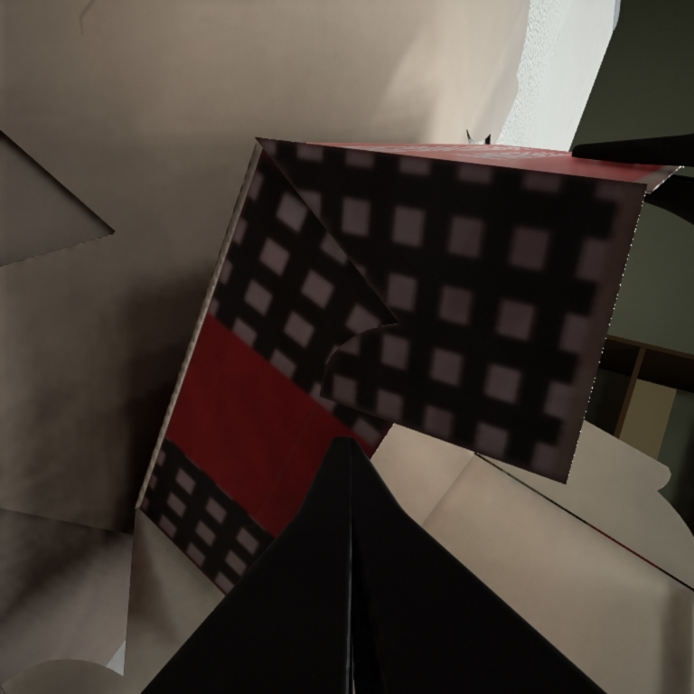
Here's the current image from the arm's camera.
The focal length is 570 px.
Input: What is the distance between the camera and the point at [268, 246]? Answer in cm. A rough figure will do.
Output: 13 cm
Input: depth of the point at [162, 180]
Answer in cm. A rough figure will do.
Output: 17 cm
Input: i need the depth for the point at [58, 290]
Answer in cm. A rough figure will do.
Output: 15 cm
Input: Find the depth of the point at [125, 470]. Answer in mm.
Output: 186 mm
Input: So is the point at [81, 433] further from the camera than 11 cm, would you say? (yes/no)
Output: yes
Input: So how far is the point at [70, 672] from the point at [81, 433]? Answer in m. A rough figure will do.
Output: 0.06 m
